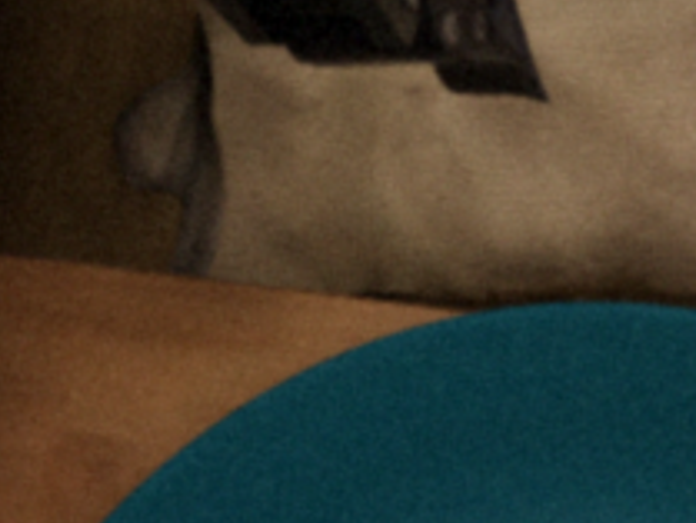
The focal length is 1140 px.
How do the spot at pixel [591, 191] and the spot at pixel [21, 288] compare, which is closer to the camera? It looks like the spot at pixel [21, 288] is nearer.
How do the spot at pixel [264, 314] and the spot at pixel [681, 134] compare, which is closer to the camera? It looks like the spot at pixel [264, 314] is nearer.
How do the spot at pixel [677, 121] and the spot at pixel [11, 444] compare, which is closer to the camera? It looks like the spot at pixel [11, 444] is nearer.
